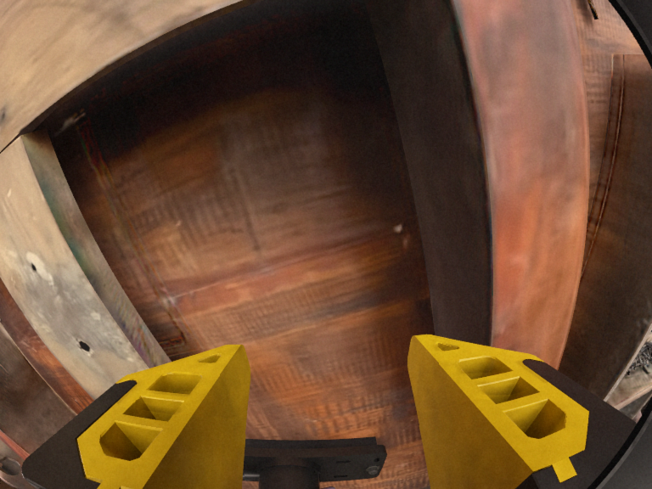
- Which is further into the scene, pixel (473, 118) or pixel (130, 287)?
- pixel (130, 287)
- Give me the depth of pixel (124, 36).
- 8.4 centimeters
- What distance is pixel (391, 343) from the camera at?
- 23.3 centimeters
- Is the distance from the camera to pixel (160, 183) greater than the distance to pixel (286, 62)?
- yes
- From this vantage point, how far off is pixel (232, 311)?
- 21.1 centimeters
- How far apart, point to point, are pixel (124, 36) and pixel (130, 287)?
- 16.9 centimeters
